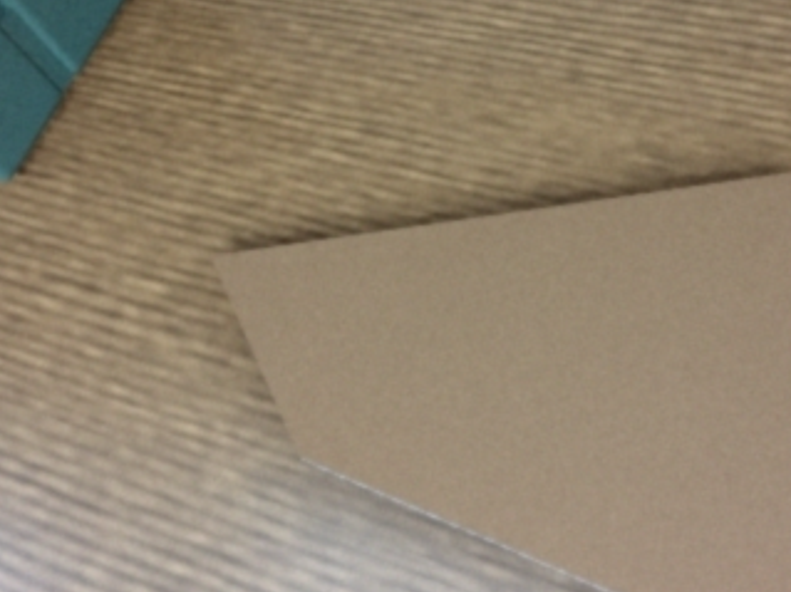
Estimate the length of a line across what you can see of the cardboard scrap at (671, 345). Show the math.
Physical size ~ 5.2 cm
Edges: (571, 576), (744, 178)
Size in the image = sqrt((744 - 571)**2 + (576 - 178)**2) = 434 px
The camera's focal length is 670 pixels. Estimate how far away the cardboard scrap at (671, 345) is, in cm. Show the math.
Depth = focal length * physical size / size in the image = 670 * 5.2 / 434 = 8.0 cm
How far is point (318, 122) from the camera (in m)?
0.103
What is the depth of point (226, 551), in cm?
8.1
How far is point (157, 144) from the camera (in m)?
0.105
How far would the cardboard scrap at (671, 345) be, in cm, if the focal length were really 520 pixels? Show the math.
Depth = focal length * physical size / size in the image = 520 * 5.2 / 434 = 6.2 cm
